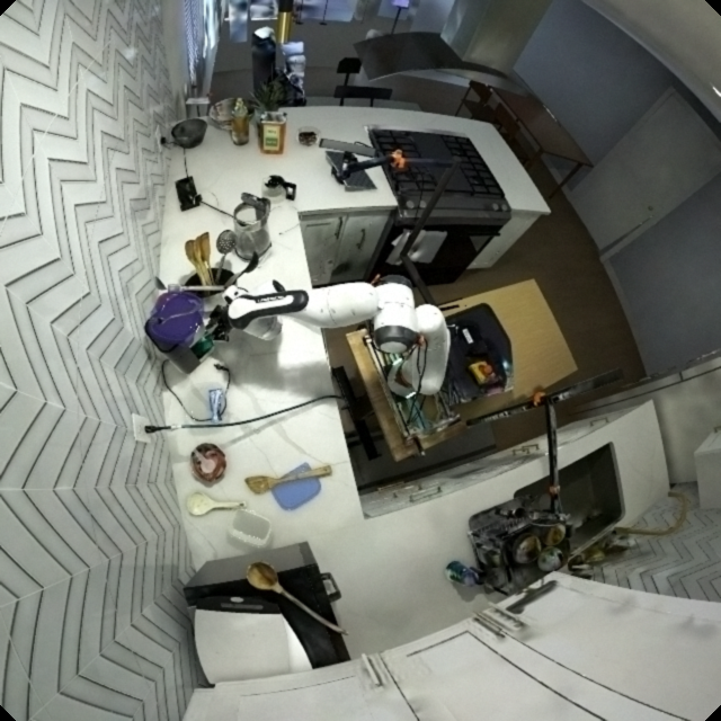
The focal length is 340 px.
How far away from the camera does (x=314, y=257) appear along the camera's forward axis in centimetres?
192.8

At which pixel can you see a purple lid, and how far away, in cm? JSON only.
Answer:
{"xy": [184, 334], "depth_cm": 94.5}

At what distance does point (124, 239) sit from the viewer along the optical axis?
2.800 feet

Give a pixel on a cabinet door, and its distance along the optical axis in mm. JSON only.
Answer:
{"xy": [356, 231], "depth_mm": 1784}

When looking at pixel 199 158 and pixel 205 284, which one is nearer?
pixel 205 284

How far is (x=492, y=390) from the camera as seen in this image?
1374 millimetres

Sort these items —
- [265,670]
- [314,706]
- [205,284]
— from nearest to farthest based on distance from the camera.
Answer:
[314,706]
[265,670]
[205,284]

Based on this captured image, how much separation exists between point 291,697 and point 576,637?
66.0cm

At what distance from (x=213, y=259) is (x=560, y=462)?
5.859 feet

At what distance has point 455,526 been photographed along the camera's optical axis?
1.185 metres

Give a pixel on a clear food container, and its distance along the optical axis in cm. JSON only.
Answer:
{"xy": [243, 526], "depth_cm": 103.7}

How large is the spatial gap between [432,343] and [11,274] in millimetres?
970

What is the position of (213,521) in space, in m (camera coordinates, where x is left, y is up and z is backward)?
(0.506, -0.553, -1.021)

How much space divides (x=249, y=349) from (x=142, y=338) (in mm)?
401

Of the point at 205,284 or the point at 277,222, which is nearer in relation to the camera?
the point at 205,284

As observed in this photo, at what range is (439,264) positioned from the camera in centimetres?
224.1

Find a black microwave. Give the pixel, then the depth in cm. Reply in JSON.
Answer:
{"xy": [314, 638], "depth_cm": 69.3}

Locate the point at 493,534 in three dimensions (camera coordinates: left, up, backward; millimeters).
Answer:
(-495, -646, -1097)

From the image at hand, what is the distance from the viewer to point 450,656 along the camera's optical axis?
1.940 feet

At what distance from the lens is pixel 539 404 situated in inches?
39.46

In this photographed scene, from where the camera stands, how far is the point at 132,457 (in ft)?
2.425

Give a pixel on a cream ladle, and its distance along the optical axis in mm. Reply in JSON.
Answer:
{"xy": [194, 503], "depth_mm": 1018}
